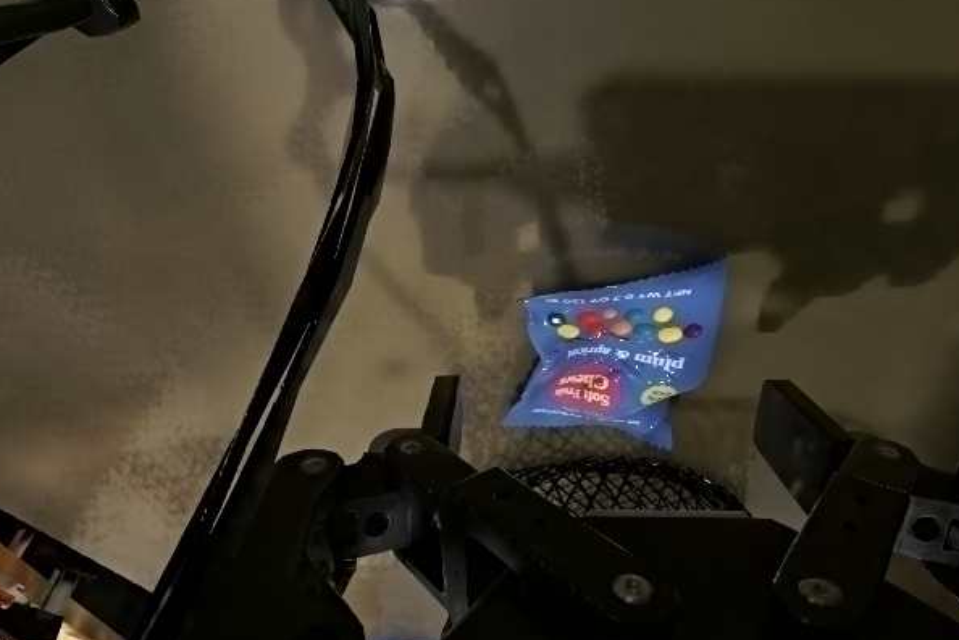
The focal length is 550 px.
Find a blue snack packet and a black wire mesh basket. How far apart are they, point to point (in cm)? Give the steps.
Blue snack packet: at (617, 345), depth ≈ 18.3 cm
Black wire mesh basket: at (556, 471), depth ≈ 25.3 cm
Difference across the image ≈ 5.6 cm
Depth difference = 25.3 - 18.3 = 7.0 cm
Total distance = sqrt(difference across the image^2 + depth difference^2) = sqrt(5.6^2 + 7.0^2) = 9.0 cm
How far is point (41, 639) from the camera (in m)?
0.535
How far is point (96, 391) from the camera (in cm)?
22.1
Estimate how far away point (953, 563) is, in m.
0.114
